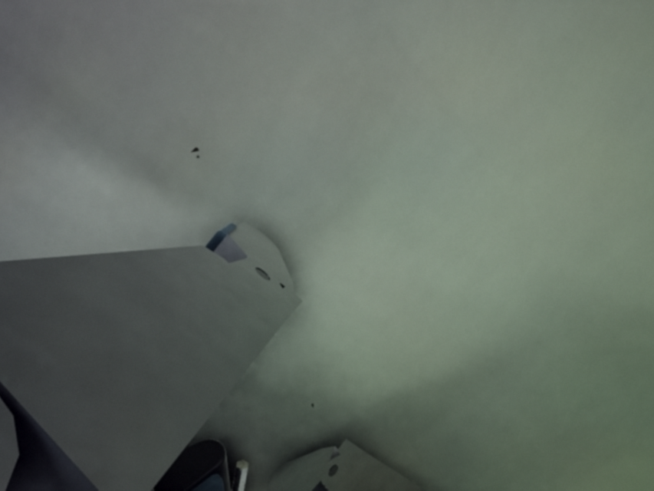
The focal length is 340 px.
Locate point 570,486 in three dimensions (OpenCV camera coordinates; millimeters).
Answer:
(97, 97, 144)

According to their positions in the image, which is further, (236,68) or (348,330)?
(348,330)

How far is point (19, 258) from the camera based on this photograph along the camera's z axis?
10.7cm

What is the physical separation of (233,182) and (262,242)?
2.5 centimetres

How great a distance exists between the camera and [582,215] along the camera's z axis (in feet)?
0.386

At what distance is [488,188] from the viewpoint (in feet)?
0.371

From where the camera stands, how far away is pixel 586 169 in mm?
114

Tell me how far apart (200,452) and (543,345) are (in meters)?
0.129

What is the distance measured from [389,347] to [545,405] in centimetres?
6.5

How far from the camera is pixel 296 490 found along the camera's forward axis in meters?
0.114

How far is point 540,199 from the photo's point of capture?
115 mm

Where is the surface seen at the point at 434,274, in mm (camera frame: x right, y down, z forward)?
(36, 10, 119)

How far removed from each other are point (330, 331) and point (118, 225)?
8.0 cm

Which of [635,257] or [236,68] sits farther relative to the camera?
[635,257]

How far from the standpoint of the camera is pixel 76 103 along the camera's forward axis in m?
0.098

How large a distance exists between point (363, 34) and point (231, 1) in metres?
0.039

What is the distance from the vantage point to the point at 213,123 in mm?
102

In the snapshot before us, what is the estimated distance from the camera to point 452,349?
12.6cm

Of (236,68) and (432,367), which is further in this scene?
(432,367)

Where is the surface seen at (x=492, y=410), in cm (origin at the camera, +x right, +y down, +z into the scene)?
(6.2, 6.2, 13.3)

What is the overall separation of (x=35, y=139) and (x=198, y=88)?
5.3cm
